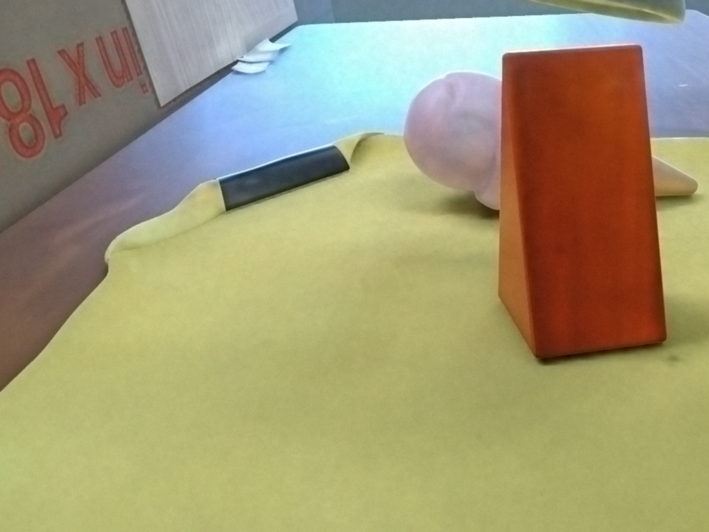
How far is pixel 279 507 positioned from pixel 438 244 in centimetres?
9.8

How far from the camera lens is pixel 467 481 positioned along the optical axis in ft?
0.365

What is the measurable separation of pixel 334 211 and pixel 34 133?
0.121 m

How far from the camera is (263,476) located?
11.6 centimetres

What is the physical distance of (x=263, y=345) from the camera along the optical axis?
0.497ft

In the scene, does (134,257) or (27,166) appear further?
(27,166)

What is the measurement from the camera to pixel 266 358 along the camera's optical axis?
147 mm

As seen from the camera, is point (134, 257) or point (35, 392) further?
point (134, 257)

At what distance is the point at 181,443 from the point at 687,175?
0.165 meters

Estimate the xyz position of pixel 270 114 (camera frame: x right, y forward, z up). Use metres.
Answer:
(-0.041, 0.334, 0.075)

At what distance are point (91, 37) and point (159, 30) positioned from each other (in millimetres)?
61

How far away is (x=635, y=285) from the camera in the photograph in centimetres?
13.7

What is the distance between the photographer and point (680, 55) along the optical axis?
0.389m

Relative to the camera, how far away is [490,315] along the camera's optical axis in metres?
0.155

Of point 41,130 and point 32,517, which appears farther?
point 41,130

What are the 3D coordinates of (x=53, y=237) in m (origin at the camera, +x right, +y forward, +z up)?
(-0.096, 0.219, 0.009)

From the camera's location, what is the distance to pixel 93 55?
0.293 metres

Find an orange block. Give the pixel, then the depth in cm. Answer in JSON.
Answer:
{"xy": [569, 216], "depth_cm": 13.5}
